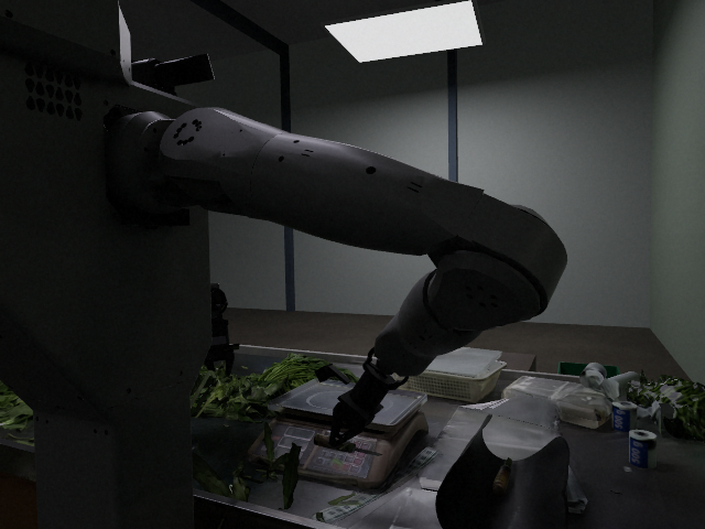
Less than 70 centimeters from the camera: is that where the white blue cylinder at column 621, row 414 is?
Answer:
No.
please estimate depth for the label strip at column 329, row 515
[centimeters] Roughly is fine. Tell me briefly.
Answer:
Around 92 centimeters.
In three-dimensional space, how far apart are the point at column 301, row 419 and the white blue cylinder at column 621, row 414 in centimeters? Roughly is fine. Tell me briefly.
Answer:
I'd say 83 centimeters.
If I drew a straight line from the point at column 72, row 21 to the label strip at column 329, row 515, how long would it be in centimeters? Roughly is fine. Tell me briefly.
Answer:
Roughly 88 centimeters.
